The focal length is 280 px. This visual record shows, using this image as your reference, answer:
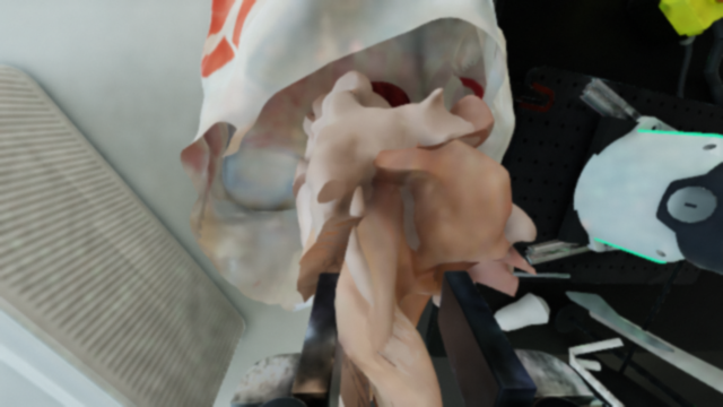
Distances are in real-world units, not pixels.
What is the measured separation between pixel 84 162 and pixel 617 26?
63.8 centimetres

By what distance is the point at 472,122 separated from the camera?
0.130 metres

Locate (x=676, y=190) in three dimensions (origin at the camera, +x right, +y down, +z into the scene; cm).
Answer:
(31.9, -1.3, 28.3)

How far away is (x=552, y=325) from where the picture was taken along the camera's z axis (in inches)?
19.61

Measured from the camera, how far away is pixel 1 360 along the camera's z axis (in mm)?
187

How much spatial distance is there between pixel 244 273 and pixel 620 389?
0.468m

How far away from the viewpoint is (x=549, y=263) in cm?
42.6

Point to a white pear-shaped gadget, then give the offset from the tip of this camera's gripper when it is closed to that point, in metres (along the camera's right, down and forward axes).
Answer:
(508, 317), offset (0.218, 0.148, 0.344)

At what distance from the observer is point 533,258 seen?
15.79 inches

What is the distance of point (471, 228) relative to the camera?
4.62 inches

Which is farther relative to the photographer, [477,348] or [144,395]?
[144,395]

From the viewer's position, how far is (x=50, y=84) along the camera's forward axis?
0.270 meters

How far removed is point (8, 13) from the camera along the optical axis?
0.250 metres

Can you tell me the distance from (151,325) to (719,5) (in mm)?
687

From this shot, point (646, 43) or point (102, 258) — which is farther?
point (646, 43)

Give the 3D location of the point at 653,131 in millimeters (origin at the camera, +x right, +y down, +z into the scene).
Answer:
(354, -87, 339)

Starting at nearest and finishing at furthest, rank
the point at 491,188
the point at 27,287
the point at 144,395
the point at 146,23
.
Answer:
the point at 491,188 < the point at 27,287 < the point at 144,395 < the point at 146,23

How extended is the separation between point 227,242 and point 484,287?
38.2cm
